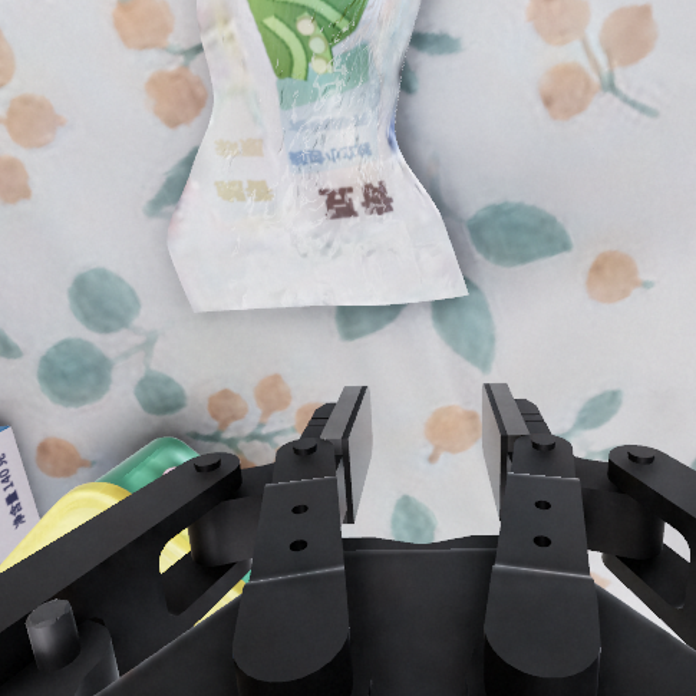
Tell me which of pixel (688,471) and pixel (386,138) sits nearer to the lens. Answer in a sentence.
Answer:
Pretty sure it's pixel (688,471).
How far into the scene is pixel (151,680), counting from the camera (cm)? Tell me briefly.
Answer:
6.6 cm, roughly.
Find the depth of pixel (119,690). In cm, please. Tell me briefly.
Answer:
About 6.6 cm.
How far off is pixel (688,471) from pixel (78,603) (cm)? Answer in a sentence.
Answer:
My estimate is 10.3 cm.
Tell me how far into the scene pixel (240,187) sits, measured from the camera. In cm, please. Answer in a sentence.
Answer:
Its depth is about 21.7 cm.
